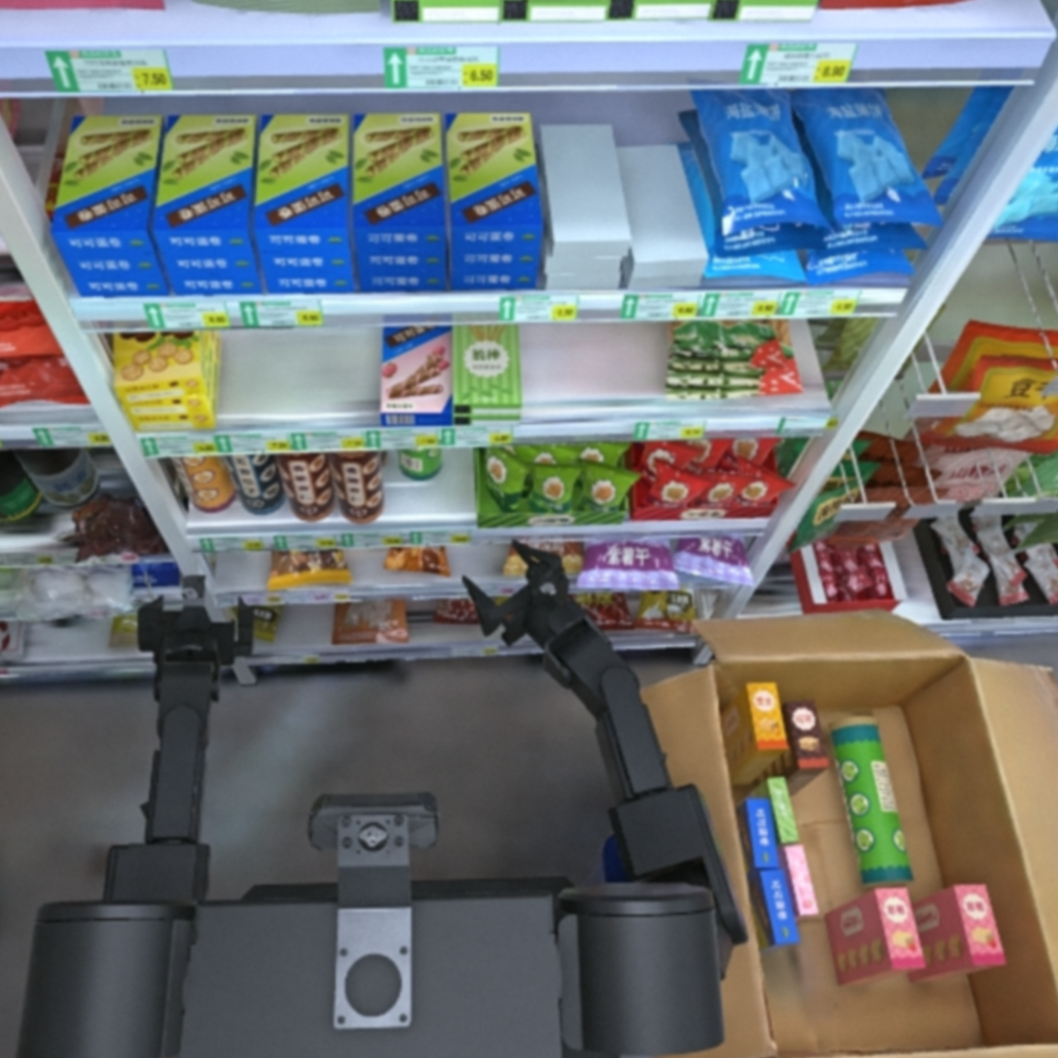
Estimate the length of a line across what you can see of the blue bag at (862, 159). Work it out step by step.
Physical size: about 8.7 cm
Endpoints: (824, 175), (903, 144)
Size in pixels = sqrt((903 - 824)^2 + (175 - 144)^2) = 85 px
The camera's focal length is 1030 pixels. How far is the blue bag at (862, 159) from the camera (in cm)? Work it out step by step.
Depth = focal length * physical size / size in pixels = 1030 * 8.7 / 85 = 105.4 cm
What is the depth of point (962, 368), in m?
1.382
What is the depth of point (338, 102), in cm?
115.7
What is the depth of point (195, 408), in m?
1.186
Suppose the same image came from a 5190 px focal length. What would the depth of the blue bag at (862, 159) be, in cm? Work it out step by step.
Depth = focal length * physical size / size in pixels = 5190 * 8.7 / 85 = 531.2 cm
